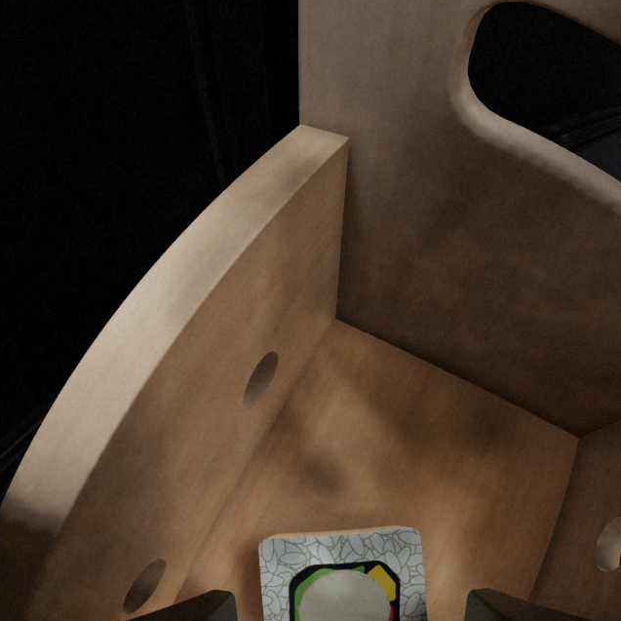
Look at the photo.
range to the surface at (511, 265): 6.6 cm
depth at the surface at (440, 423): 10.1 cm
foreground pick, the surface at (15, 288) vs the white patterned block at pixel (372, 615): the white patterned block at pixel (372, 615)
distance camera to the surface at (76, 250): 8.7 cm
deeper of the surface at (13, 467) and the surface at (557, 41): the surface at (557, 41)
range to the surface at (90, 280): 9.7 cm
